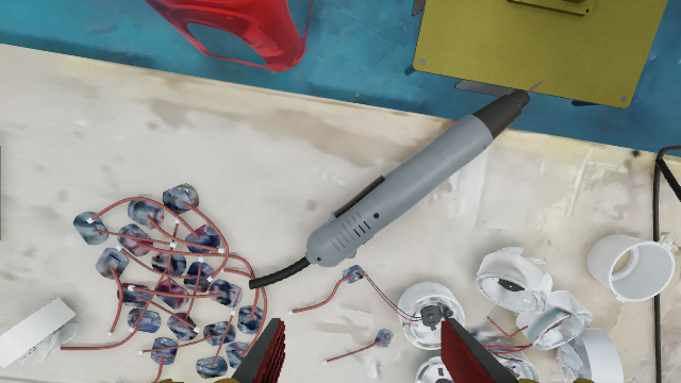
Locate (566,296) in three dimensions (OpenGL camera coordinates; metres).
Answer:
(0.190, -0.088, -0.255)

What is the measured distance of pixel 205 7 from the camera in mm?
545

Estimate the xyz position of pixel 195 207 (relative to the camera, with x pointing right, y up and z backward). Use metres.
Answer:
(-0.124, -0.014, -0.260)

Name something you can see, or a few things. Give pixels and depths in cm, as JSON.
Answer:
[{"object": "red plastic stool", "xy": [267, 16], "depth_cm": 60.5}, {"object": "white round housing", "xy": [519, 276], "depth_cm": 23.3}, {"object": "grey electric screwdriver", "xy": [433, 166], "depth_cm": 22.8}, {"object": "circuit board", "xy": [178, 197], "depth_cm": 25.9}, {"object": "white sleeve", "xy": [601, 257], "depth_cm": 26.3}]

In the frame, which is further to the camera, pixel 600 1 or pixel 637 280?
pixel 600 1

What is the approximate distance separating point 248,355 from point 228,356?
0.20m

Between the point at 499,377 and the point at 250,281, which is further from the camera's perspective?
the point at 250,281

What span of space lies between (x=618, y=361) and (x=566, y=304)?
2.48 inches

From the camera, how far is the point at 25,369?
0.25 m

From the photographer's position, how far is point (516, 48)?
0.65m

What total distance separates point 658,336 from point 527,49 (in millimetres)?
579

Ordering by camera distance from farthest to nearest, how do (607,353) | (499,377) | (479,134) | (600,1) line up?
(600,1)
(607,353)
(479,134)
(499,377)

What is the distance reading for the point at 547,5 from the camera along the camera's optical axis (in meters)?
0.62

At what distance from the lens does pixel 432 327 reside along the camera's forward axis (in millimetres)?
276

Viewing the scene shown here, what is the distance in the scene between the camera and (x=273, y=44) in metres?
0.72

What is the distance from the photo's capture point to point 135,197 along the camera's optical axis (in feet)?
0.83

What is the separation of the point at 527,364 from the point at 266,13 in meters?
0.67

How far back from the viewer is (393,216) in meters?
0.24
